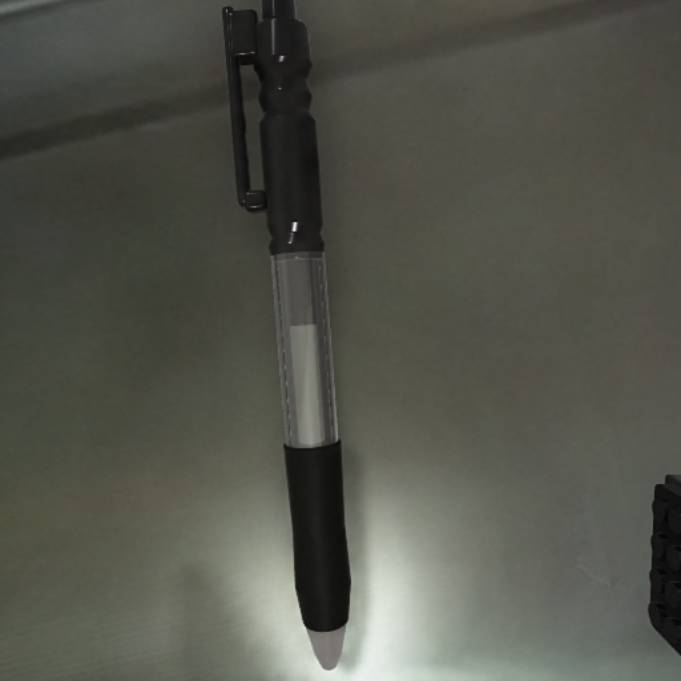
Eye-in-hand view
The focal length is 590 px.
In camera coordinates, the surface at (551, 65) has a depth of 4.9 in.
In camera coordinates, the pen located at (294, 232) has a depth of 4.5 in.
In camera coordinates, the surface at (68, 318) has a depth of 5.0 in.
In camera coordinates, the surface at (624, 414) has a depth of 5.1 in.
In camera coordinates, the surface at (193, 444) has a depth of 5.0 in.
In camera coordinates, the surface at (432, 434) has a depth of 5.1 in.
